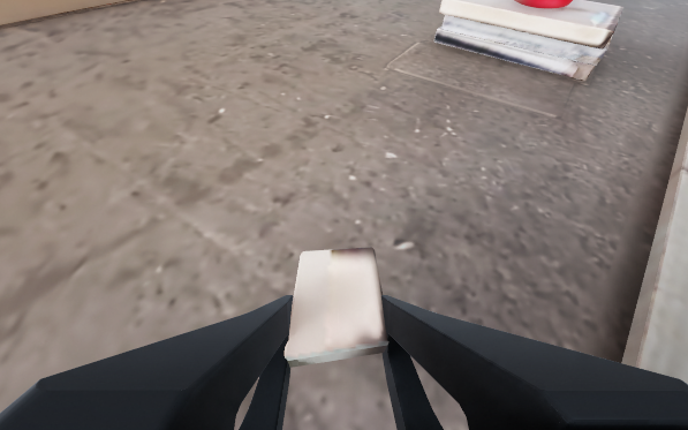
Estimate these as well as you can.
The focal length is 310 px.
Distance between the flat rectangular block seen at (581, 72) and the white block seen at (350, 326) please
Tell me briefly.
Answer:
The distance is about 34.8 cm.
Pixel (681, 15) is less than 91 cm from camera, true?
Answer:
Yes
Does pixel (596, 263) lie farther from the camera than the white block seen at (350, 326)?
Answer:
Yes
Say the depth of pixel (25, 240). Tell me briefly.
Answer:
About 17.2 cm.
